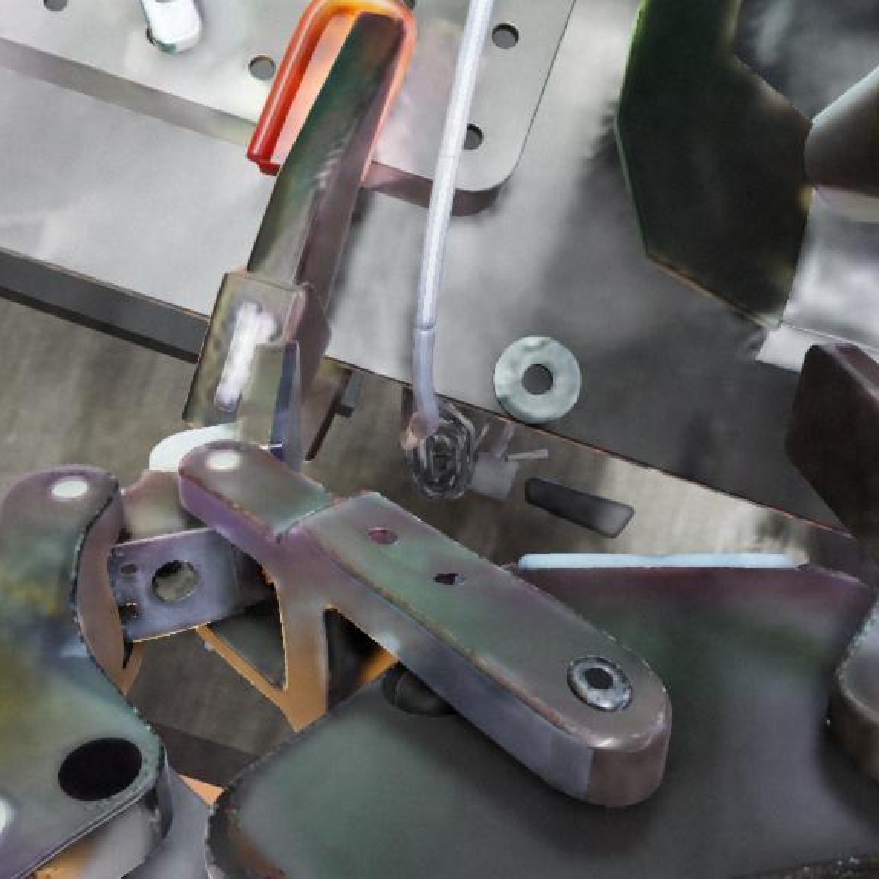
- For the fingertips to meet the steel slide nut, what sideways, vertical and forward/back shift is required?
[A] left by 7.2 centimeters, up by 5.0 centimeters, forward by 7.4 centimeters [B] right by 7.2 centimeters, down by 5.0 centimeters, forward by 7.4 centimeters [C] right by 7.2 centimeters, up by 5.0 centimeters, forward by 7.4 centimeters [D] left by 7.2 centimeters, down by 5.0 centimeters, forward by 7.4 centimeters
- [A]
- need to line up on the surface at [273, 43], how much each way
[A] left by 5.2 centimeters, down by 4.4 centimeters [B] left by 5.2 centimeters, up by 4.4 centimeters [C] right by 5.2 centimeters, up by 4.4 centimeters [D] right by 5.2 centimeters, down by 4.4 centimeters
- [B]
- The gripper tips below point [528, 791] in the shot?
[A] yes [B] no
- [B]
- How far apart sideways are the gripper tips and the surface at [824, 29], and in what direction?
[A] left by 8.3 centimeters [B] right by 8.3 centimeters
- [B]
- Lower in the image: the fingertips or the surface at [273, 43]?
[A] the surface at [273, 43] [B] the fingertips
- [B]
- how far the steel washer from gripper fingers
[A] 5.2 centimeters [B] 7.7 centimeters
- [A]
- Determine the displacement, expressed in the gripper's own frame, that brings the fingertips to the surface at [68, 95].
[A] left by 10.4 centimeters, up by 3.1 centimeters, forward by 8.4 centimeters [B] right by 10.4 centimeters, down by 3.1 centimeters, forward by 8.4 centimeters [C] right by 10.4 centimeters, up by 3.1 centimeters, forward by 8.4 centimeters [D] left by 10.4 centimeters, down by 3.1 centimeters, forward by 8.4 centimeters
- [A]
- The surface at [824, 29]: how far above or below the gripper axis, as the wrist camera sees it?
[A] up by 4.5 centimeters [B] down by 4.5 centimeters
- [A]
